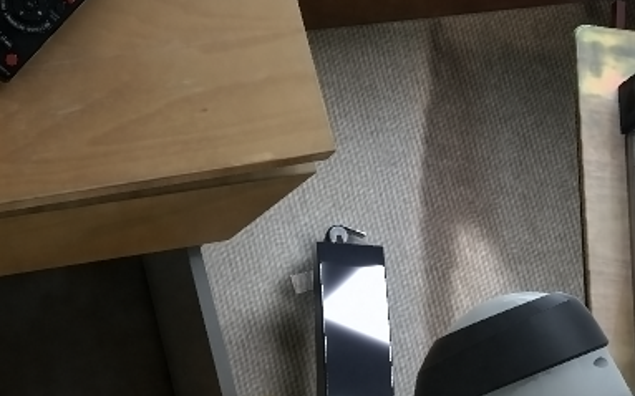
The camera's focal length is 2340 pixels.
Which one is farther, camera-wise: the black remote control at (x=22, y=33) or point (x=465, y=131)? point (x=465, y=131)
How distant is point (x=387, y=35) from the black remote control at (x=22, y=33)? 1.03m
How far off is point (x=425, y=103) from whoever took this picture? 2.55m
